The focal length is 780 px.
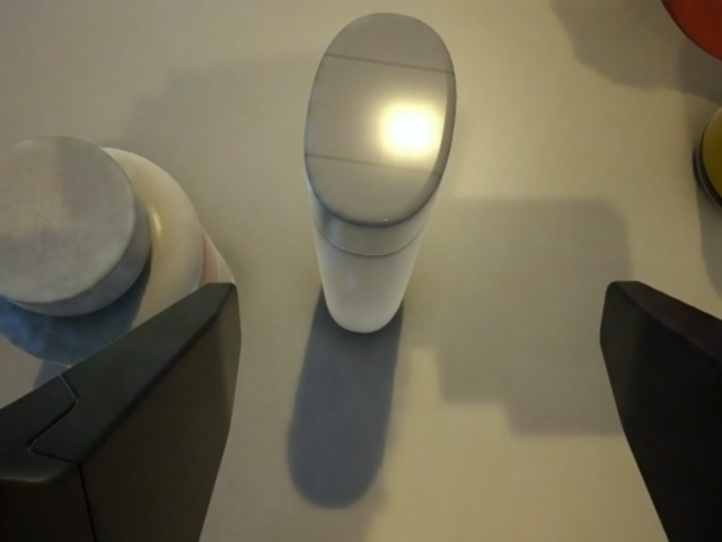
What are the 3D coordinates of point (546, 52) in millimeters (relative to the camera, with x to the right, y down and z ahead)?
(68, -80, 286)

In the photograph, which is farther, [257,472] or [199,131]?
[199,131]

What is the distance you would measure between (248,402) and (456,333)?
0.072 metres

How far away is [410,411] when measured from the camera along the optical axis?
25.3 centimetres

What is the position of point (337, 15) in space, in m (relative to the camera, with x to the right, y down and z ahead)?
(-0.009, -0.094, 0.289)

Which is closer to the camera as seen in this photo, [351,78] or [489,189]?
[351,78]

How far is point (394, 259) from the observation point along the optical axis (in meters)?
0.170

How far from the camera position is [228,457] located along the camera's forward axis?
0.815 feet

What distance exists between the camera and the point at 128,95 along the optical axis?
0.918ft

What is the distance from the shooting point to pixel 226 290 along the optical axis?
0.107m

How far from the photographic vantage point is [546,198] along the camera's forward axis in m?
0.272

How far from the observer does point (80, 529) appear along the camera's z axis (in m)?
0.064

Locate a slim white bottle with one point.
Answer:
[359, 287]

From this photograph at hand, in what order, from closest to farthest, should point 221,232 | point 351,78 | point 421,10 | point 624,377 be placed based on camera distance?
1. point 624,377
2. point 351,78
3. point 221,232
4. point 421,10

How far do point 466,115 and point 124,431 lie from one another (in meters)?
0.227

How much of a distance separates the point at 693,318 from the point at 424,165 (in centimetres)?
6.5

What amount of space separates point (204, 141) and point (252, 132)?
0.056 ft

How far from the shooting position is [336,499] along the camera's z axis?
24.6 centimetres
